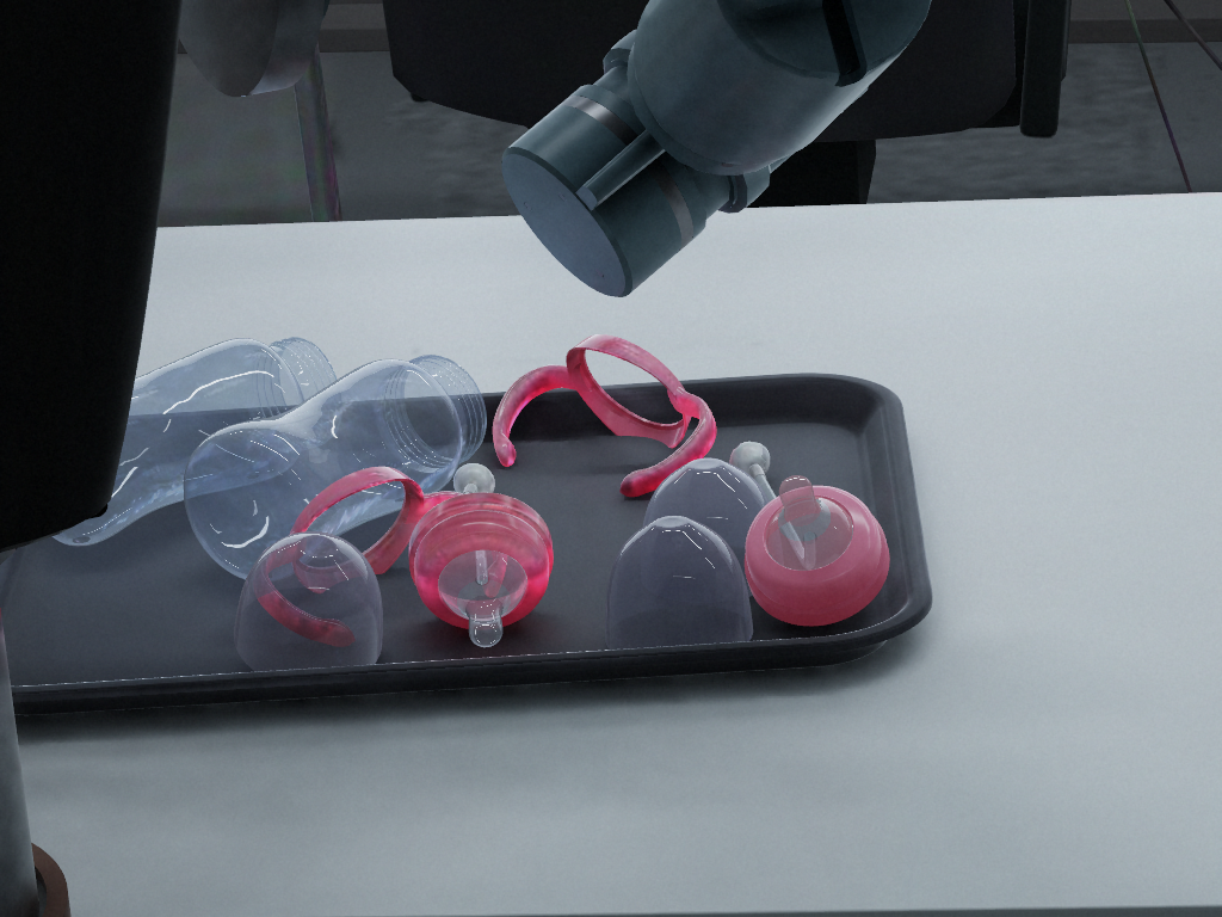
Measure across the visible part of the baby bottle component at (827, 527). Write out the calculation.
Real span: about 5.4 cm
Endpoints: (745, 539), (877, 520)
Apparent span = sqrt((877 - 745)^2 + (539 - 520)^2) = 133 px
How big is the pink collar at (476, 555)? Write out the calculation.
Real span: about 5.9 cm
Endpoints: (428, 512), (535, 607)
Apparent span = sqrt((535 - 428)^2 + (607 - 512)^2) = 143 px
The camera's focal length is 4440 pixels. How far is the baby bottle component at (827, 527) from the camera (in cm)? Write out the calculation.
Distance = focal length * real span / apparent span = 4440 * 5.4 / 133 = 180.3 cm
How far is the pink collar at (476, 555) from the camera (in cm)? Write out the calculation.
Distance = focal length * real span / apparent span = 4440 * 5.9 / 143 = 183.2 cm
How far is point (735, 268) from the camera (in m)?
2.254
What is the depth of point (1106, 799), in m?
1.662
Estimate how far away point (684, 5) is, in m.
1.577
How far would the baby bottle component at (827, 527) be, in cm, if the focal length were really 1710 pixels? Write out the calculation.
Distance = focal length * real span / apparent span = 1710 * 5.4 / 133 = 69.4 cm
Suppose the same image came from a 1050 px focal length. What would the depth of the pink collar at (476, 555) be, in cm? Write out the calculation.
Distance = focal length * real span / apparent span = 1050 * 5.9 / 143 = 43.3 cm
